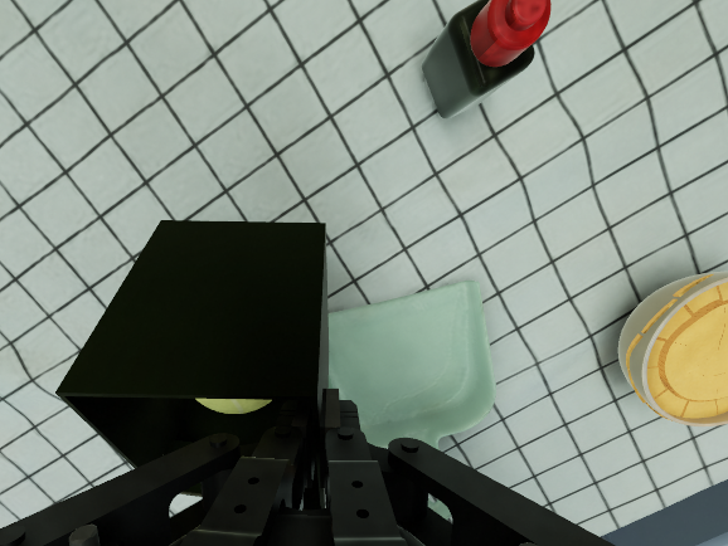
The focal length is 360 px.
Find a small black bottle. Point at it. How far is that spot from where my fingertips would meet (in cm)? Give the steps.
Where the fingertips would meet: at (320, 418), depth ≈ 14.9 cm
Small black bottle: at (454, 57), depth ≈ 19.8 cm
Forward = object depth - fingertip depth = 19.8 - 14.9 = 4.9 cm
Right of the fingertips ≈ 7.3 cm
Down from the fingertips ≈ -18.2 cm
Distance = √(forward² + right² + down²) = √(4.9² + 7.3² + (-18.2)²) = 20.2 cm
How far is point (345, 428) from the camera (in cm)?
11.1
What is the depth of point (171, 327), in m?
0.133
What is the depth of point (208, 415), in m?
0.217
